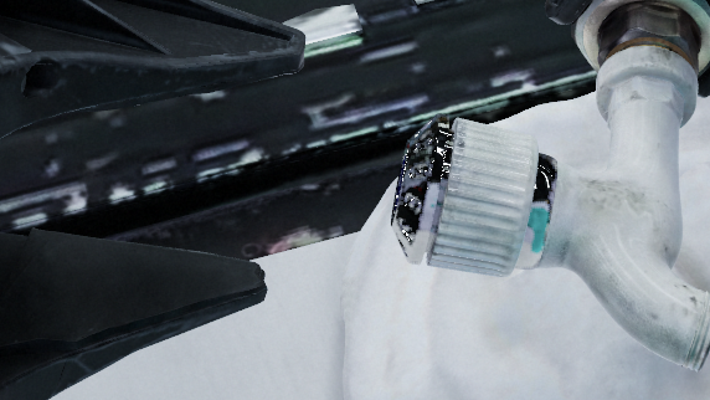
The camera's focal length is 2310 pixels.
The surface at (476, 370) and the surface at (225, 307): which of them is farther from the lens?
surface at (476, 370)
depth from camera for the surface at (185, 19)
Answer in m. Roughly is fine. Leave out the unit.
0.58
Answer this for the image: the surface at (371, 347) closer to the camera than the surface at (523, 226)?
No
